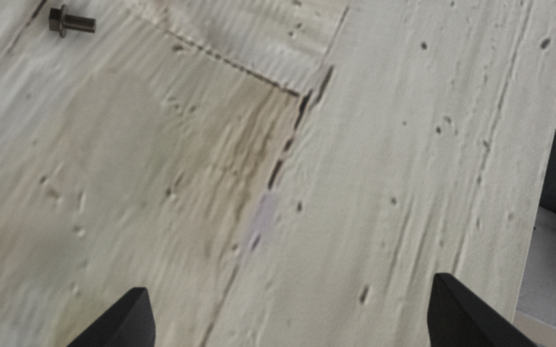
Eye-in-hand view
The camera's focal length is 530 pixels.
The loose dark bolt at (59,20) lies at a distance from the spot at (146,324) of about 15.3 cm.
The loose dark bolt at (59,20) is at a depth of 21.4 cm.
Between the spot at (519,320) and the spot at (533,278), the distance is 7.7 cm.
The range from the camera to the spot at (519,320) is 87.5 cm.
The spot at (150,345) lies at roughly 11.2 cm from the camera.
